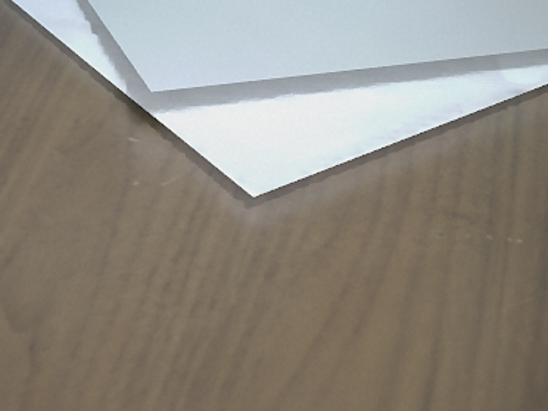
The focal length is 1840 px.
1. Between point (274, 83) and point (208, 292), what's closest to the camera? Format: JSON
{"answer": "point (208, 292)"}
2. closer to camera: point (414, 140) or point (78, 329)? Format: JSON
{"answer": "point (78, 329)"}
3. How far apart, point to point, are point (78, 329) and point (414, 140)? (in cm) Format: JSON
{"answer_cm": 14.3}
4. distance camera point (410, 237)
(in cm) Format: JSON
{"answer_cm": 54.0}
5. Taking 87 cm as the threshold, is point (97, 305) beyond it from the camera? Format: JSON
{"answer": false}
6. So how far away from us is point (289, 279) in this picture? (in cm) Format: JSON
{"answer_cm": 51.7}
